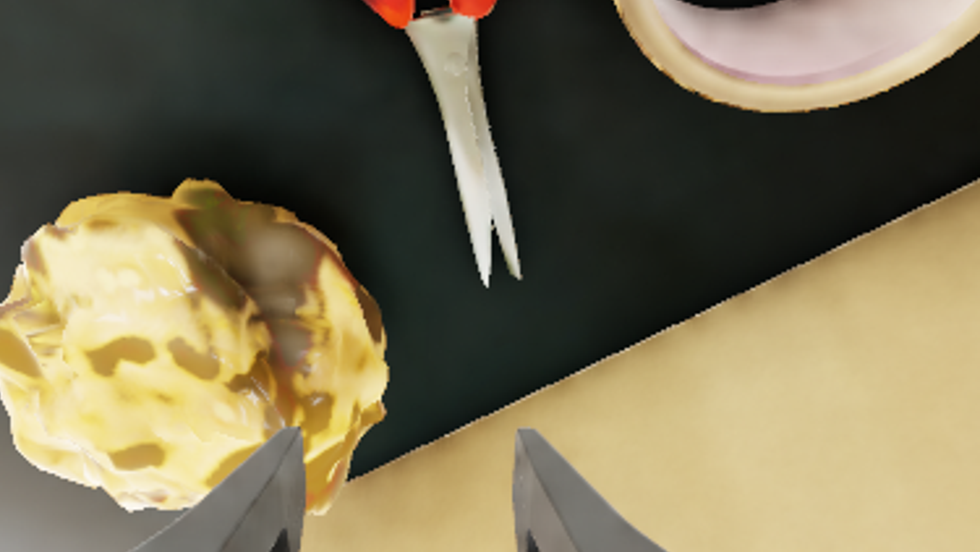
Forward gap along the tool axis between gripper tips and point <902, 249>?
Answer:
About 9.9 cm.
In this image, how far are the gripper's fingertips from point <299, 412>?
Answer:
About 9.3 cm.
My fingers vs point <902, 249>: how far apart, left to right?
Answer:
14.3 cm right.
